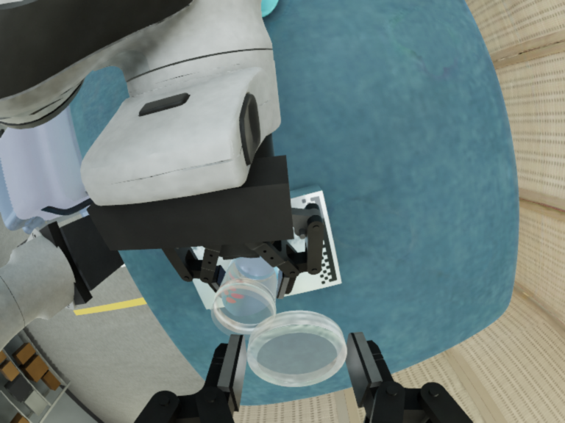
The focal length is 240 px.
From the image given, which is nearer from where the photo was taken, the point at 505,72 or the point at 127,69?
the point at 127,69

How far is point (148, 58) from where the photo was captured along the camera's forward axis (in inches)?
3.16

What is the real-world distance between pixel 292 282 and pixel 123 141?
18.8cm

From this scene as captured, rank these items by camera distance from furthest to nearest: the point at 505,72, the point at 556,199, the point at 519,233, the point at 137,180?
the point at 519,233 > the point at 505,72 > the point at 556,199 > the point at 137,180

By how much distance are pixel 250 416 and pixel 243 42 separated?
1.000 meters

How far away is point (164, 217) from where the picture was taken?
0.287 feet

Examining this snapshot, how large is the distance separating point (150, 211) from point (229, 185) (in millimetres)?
39

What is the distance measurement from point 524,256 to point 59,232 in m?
1.399

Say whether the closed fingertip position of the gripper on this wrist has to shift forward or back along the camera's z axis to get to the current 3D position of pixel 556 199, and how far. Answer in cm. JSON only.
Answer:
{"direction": "forward", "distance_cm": 25.4}

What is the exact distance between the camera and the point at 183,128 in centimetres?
6.6

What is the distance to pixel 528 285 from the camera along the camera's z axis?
0.608 m

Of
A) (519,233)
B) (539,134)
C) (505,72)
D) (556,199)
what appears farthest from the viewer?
(519,233)

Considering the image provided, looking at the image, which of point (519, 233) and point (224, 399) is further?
point (519, 233)

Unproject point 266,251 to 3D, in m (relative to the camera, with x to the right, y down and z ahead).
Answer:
(-0.012, 0.030, 0.182)

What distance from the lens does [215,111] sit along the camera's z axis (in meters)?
0.071

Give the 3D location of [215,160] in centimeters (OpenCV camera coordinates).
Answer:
(-1.9, -1.4, 6.6)

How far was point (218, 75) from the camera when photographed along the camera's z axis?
0.091m

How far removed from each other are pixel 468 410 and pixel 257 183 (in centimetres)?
90.7

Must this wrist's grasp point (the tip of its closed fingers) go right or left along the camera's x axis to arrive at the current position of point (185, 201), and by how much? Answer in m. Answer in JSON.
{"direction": "left", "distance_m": 0.043}

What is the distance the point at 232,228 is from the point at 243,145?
0.032 meters

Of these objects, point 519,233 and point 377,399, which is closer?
point 377,399

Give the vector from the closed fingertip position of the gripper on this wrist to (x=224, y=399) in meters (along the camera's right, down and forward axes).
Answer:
(-0.030, -0.002, -0.043)

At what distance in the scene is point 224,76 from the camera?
92 mm

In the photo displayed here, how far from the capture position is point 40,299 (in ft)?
0.825

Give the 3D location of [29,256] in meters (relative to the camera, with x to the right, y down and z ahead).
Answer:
(-0.452, 0.081, 0.259)

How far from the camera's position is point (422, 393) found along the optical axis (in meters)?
0.067

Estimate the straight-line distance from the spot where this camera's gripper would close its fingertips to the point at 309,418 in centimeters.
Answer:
78.8
